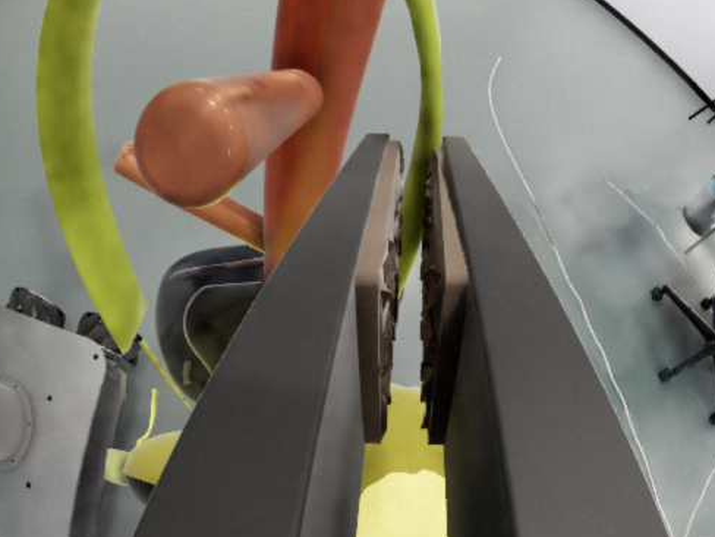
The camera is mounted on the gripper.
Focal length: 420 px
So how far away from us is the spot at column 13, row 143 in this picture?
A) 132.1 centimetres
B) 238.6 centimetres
A)
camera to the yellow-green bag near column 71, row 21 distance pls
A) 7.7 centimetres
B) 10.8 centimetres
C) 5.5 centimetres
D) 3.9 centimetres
C)
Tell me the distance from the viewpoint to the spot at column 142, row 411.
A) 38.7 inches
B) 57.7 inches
A)
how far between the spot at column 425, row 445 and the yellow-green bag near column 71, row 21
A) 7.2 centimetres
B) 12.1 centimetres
B)
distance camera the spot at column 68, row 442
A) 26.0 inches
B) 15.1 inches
A)
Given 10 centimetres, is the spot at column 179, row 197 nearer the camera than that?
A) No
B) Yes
B)
